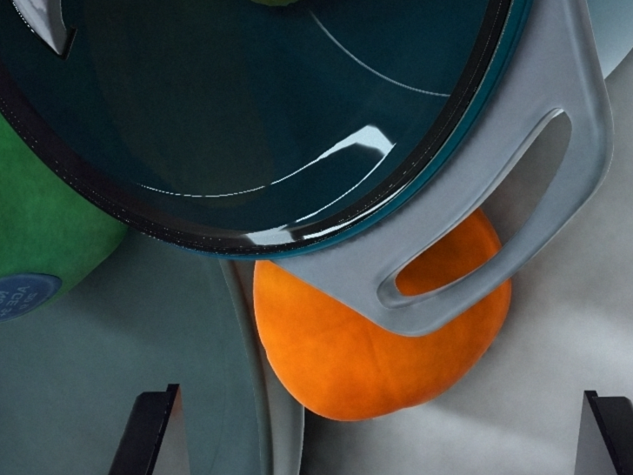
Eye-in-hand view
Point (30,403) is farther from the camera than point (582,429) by 7.1in.
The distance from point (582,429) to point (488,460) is 3.4in.
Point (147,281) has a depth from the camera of 11.1in.
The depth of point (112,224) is 10.2in.
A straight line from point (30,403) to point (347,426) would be 5.0in long.
